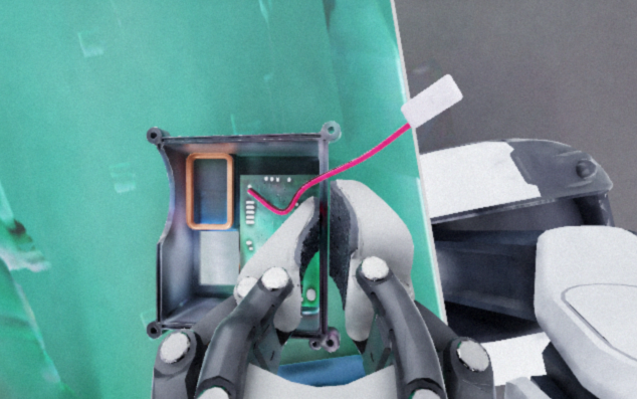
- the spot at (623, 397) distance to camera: 193 millimetres.
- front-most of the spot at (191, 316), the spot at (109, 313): The spot at (191, 316).
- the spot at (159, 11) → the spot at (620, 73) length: 1470 millimetres.
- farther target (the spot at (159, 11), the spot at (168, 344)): The spot at (159, 11).
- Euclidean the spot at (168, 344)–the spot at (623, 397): 298 millimetres.
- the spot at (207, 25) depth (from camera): 193 millimetres.
